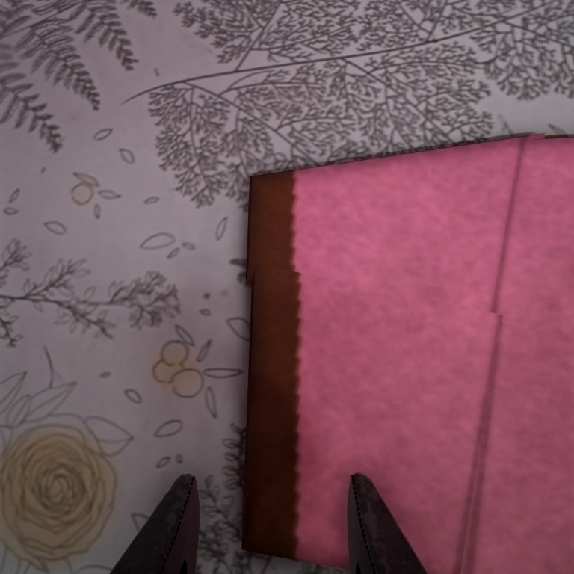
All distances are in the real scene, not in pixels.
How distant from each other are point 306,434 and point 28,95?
149 mm

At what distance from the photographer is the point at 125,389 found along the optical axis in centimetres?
12.8

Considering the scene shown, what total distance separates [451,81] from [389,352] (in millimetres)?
86

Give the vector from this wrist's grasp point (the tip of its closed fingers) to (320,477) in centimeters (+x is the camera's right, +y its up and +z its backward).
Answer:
(1.2, -0.4, -1.9)

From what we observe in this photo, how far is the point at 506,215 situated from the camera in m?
0.116

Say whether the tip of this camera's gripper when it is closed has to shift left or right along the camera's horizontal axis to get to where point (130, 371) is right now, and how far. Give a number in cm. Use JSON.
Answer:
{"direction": "left", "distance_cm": 4.5}

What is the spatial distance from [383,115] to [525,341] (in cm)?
7.8

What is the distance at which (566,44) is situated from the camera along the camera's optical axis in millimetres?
127

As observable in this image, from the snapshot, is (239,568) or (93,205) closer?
(239,568)

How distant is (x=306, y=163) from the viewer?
0.131 m

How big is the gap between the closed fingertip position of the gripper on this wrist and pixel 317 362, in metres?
0.037

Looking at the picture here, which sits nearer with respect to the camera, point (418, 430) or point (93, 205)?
point (418, 430)

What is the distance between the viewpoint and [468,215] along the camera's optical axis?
0.117 meters

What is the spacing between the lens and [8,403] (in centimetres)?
13.2

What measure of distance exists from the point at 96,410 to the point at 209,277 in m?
0.053

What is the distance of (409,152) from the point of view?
0.419ft

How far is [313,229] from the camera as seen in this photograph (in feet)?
0.402

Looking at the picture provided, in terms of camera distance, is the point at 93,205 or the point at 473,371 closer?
the point at 473,371

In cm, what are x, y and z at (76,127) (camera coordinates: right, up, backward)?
(-7.2, 5.5, -14.4)

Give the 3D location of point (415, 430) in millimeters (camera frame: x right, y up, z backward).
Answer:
(34, -38, -111)

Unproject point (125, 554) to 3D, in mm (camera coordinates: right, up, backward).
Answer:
(-26, -43, -68)

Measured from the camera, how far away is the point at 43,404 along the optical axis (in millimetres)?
130

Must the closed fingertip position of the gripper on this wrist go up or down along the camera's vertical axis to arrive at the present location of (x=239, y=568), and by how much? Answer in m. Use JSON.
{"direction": "down", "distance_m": 0.031}

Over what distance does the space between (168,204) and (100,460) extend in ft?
0.265
